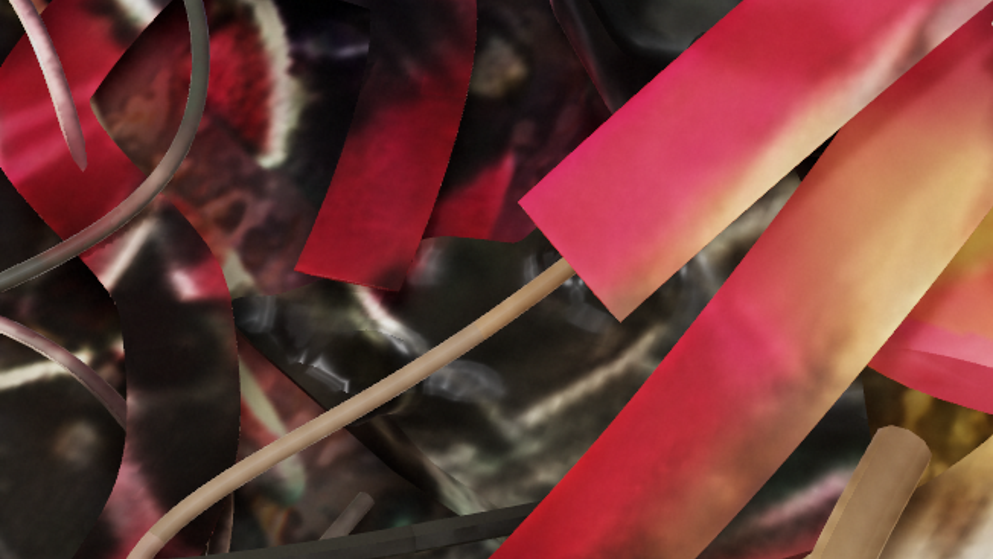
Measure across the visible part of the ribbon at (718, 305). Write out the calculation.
True size ≈ 5.8 cm
Endpoints: (558, 164), (832, 405)
Size in pixels = √((832 − 558)² + (405 − 164)²) = 365 px
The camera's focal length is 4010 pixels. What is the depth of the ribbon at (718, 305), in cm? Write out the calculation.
Depth = focal length × true size / size in pixels = 4010 × 5.8 / 365 = 63.7 cm
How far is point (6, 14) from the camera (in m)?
0.773
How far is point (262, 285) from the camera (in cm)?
73.8
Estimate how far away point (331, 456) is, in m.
0.717
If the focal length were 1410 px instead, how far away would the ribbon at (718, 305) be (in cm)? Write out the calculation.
Depth = focal length × true size / size in pixels = 1410 × 5.8 / 365 = 22.4 cm
